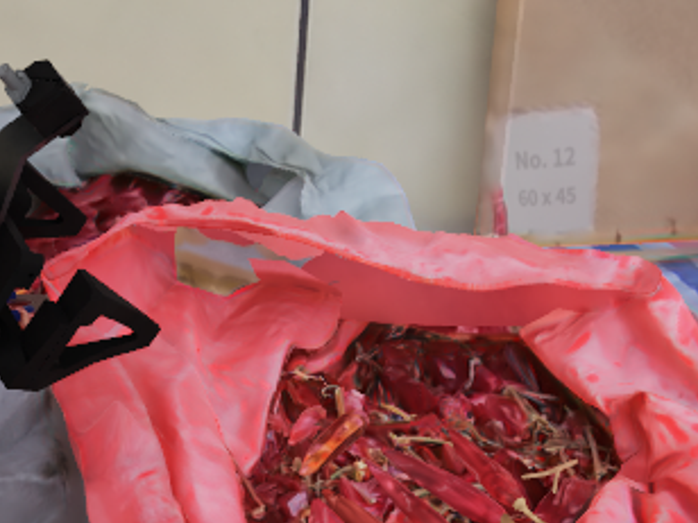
[request] What's the distance to the red chili @ (422,517) from the camera position in centimeters? No need to be exact.
[reply] Somewhere near 73 cm.
[request] Could you check if the point at (21,107) is closer to the camera than 100 cm?
[reply] Yep.
[request] Quick one: depth of the brown rectangular panel @ (610,12) in centimeters? No need to be exact.
[reply] The brown rectangular panel @ (610,12) sits about 134 cm away.
[request] How far is the mottled orange chili @ (329,444) from the brown rectangular panel @ (610,12) in centimeters? No need to be exact.
[reply] 80 cm
